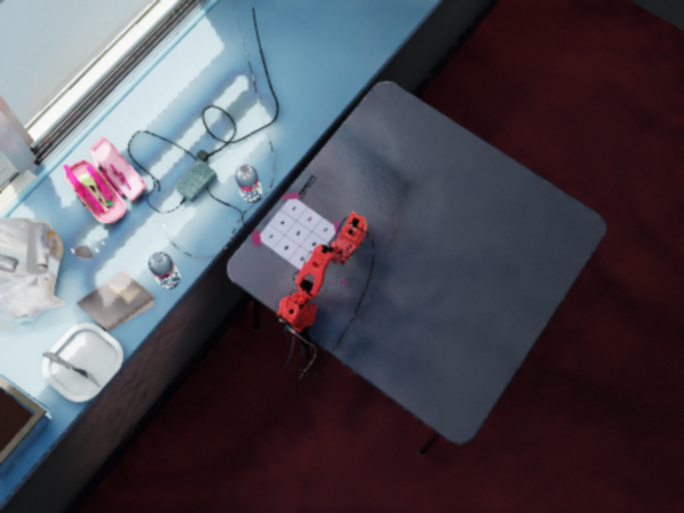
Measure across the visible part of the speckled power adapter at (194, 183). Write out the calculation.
Real size ~ 12.6 cm
Edge pixels: (183, 196), (210, 167)
Apparent size = sqrt((210 - 183)**2 + (196 - 167)**2) = 40 px
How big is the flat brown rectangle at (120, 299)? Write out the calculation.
Real size ~ 16.2 cm
Edge pixels: (94, 319), (141, 285)
Apparent size = sqrt((141 - 94)**2 + (319 - 285)**2) = 58 px
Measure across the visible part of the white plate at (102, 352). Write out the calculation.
Real size ~ 20.0 cm
Edge pixels: (57, 390), (107, 334)
Apparent size = sqrt((107 - 57)**2 + (390 - 334)**2) = 75 px
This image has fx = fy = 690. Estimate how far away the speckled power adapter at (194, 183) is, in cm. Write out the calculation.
Depth = focal length * real size / apparent size = 690 * 12.6 / 40 = 217.3 cm
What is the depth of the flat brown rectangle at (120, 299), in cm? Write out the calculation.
Depth = focal length * real size / apparent size = 690 * 16.2 / 58 = 192.7 cm
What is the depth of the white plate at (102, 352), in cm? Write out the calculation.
Depth = focal length * real size / apparent size = 690 * 20.0 / 75 = 184.0 cm
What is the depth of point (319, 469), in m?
2.53
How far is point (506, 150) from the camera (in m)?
3.03
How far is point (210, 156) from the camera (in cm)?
220.6
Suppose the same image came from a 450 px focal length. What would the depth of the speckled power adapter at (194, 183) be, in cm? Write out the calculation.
Depth = focal length * real size / apparent size = 450 * 12.6 / 40 = 141.8 cm
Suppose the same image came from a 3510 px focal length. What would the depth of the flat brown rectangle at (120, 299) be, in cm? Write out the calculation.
Depth = focal length * real size / apparent size = 3510 * 16.2 / 58 = 980.4 cm
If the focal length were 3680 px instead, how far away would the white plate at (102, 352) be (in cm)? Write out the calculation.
Depth = focal length * real size / apparent size = 3680 * 20.0 / 75 = 981.3 cm
